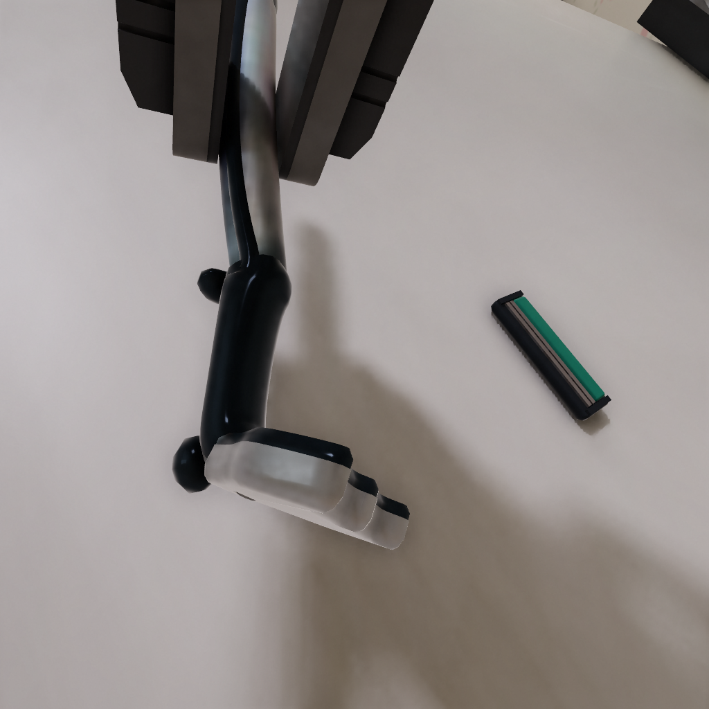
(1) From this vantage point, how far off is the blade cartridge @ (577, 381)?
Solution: about 12.6 centimeters
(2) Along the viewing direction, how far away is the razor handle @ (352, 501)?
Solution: about 4.4 centimeters
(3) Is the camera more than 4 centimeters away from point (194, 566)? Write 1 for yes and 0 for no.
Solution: 1
